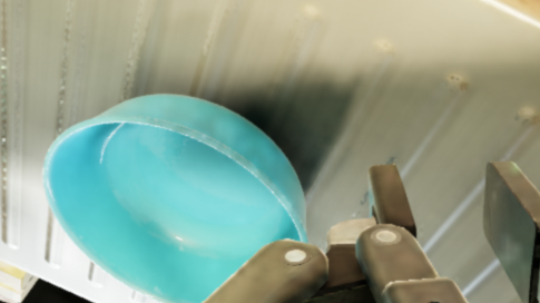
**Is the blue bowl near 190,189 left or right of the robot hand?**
left

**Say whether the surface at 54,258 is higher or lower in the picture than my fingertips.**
lower

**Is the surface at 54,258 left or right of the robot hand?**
left

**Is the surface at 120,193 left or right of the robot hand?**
left

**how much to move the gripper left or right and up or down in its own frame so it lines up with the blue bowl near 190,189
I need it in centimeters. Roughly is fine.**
left: 9 cm, then down: 5 cm

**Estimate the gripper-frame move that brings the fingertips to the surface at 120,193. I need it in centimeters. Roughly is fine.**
left: 12 cm, then down: 6 cm, then forward: 12 cm

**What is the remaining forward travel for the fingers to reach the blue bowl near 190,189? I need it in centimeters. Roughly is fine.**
about 11 cm

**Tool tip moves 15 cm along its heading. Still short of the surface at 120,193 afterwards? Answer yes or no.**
no

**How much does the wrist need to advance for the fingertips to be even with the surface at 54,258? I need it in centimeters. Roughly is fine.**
about 17 cm

